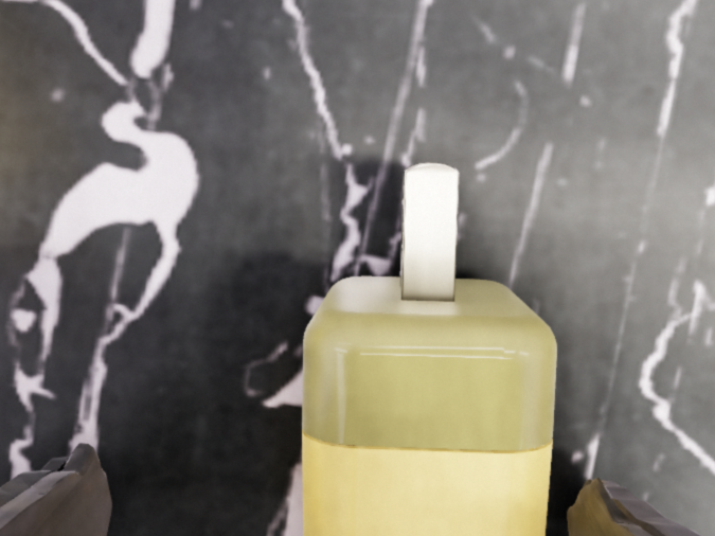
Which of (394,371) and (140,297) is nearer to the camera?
(394,371)

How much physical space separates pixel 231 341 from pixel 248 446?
0.054ft

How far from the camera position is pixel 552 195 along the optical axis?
0.403 ft

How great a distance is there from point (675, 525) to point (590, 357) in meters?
0.033

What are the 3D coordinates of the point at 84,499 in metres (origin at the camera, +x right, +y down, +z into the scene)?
(-0.037, 0.031, 0.112)

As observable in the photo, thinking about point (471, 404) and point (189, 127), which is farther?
point (189, 127)

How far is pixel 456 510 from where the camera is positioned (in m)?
0.085

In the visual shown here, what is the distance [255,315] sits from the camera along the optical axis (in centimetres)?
12.7

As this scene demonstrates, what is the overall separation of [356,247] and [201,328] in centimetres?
2.7

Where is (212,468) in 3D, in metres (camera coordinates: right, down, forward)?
(-0.023, 0.031, 0.130)

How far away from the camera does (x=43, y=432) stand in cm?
13.0

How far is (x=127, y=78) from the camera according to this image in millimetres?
124

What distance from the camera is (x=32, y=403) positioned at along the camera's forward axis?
0.130 metres

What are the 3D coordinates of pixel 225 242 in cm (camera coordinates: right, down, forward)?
(-2.0, -0.4, 12.6)

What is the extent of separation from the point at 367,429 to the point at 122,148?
64 millimetres

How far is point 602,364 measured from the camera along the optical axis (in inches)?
4.93

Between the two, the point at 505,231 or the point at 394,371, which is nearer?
the point at 394,371

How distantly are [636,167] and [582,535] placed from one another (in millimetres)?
53

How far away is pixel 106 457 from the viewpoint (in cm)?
13.0

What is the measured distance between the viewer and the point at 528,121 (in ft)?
0.401
